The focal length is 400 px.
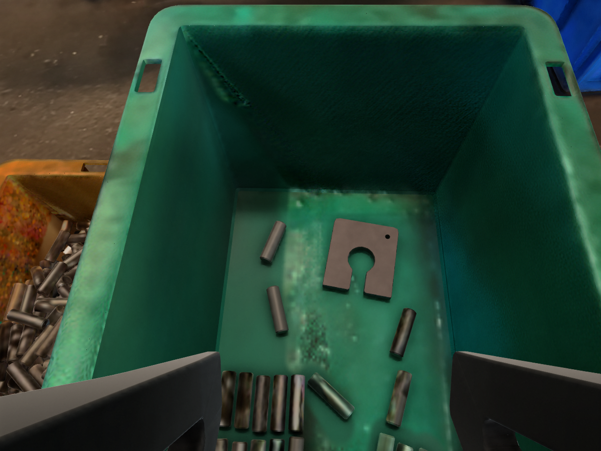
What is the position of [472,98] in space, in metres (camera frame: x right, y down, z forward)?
(0.103, -0.076, 0.237)

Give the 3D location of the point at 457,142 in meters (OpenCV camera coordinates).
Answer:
(0.108, -0.057, 0.271)

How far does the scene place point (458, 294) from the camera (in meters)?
0.267

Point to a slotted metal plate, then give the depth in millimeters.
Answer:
[378, 287], 285 millimeters

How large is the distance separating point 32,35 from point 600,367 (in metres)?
0.875

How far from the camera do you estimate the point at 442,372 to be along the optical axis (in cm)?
26.6

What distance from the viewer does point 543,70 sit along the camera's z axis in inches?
7.21

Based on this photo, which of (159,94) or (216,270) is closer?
(159,94)

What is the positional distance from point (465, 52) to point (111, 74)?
60.3 cm

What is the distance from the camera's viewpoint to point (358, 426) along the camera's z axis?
9.98 inches

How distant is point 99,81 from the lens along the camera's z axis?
63.5 cm

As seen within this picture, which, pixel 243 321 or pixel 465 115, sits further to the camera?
pixel 243 321

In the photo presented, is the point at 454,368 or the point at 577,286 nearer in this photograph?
the point at 454,368

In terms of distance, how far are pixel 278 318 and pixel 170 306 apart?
0.096 metres

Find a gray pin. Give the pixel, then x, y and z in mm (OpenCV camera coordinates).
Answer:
[278, 324], at (-15, 68, 273)

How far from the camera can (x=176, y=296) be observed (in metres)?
0.203

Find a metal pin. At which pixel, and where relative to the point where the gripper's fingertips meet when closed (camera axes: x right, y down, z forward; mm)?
(17, 314), offset (-239, 40, 240)

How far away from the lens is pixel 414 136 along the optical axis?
0.268m

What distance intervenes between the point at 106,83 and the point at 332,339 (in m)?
0.575

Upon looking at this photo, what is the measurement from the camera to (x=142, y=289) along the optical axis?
0.165 metres
